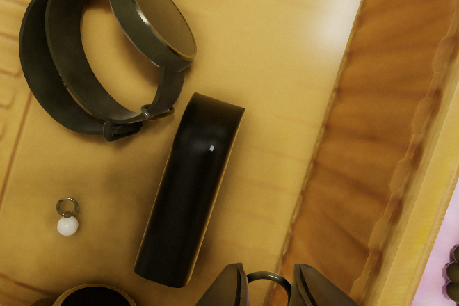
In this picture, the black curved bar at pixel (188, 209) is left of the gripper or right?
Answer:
left
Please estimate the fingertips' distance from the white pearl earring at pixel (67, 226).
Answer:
11.5cm
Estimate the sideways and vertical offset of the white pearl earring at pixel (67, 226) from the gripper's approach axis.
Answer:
7.6cm left / 3.1cm down
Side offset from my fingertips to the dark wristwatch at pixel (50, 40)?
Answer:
7.6cm left
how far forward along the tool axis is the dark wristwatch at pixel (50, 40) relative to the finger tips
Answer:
8.7cm
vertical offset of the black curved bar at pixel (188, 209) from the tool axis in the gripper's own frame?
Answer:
1.6cm down
